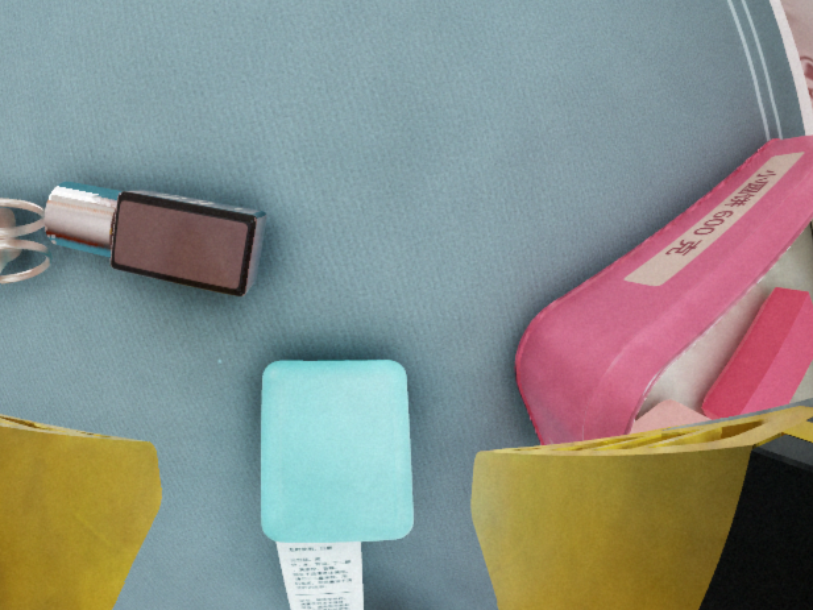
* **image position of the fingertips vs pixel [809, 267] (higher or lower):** lower
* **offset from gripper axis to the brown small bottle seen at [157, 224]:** left by 4 centimetres, up by 5 centimetres
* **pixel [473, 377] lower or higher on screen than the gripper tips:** higher
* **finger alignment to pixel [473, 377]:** right by 5 centimetres, up by 1 centimetre
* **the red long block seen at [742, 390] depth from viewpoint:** 11 centimetres
